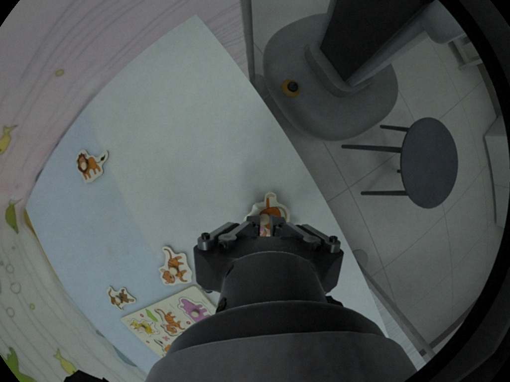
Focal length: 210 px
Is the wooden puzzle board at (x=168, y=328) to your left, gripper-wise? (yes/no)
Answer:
yes
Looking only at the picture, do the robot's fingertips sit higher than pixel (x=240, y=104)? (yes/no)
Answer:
no
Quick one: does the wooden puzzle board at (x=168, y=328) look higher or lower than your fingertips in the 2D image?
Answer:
lower
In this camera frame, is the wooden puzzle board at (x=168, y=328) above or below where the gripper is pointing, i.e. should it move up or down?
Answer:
down
